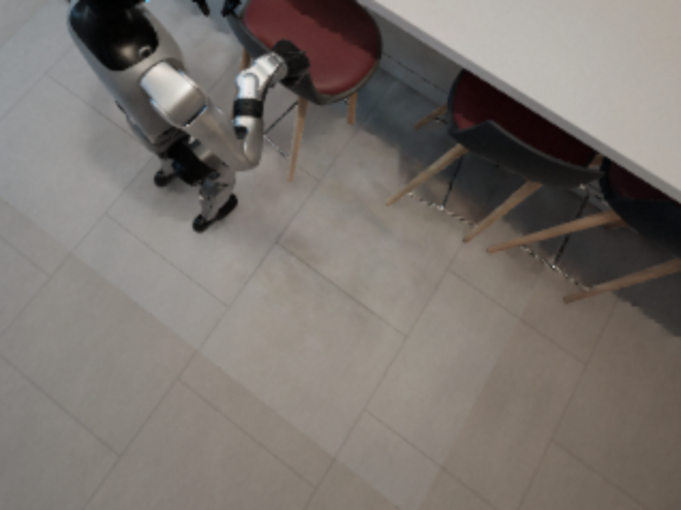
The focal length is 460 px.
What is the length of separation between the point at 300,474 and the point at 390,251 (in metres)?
0.83

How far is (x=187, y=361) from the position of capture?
167.5 cm

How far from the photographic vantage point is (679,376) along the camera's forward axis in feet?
6.45

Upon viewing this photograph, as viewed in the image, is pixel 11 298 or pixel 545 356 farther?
pixel 545 356

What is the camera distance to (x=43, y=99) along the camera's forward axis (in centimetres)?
167.2

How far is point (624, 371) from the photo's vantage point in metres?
1.93

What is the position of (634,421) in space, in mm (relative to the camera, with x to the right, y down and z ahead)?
(1036, 563, 1917)

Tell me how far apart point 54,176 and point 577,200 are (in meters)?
2.11

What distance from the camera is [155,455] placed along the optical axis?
163.0 centimetres

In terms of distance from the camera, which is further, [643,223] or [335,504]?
[335,504]

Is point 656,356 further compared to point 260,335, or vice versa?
point 656,356

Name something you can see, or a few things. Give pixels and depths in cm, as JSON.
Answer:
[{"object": "chair", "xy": [508, 142], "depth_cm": 110.2}]

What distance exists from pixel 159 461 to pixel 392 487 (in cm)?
79.7

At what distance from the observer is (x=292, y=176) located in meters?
1.75

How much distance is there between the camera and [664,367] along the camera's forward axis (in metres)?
1.96

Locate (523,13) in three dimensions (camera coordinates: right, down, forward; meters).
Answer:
(0.429, -0.573, 1.054)

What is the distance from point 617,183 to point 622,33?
40.8cm

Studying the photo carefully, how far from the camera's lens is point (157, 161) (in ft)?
5.66
